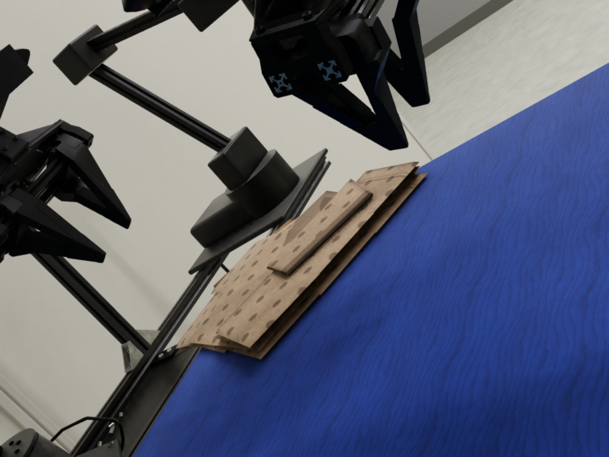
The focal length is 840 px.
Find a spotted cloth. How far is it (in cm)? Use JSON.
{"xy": [238, 324], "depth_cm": 67.9}
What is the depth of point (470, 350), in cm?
44.5
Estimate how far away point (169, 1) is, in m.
0.506
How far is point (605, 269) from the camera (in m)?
0.418
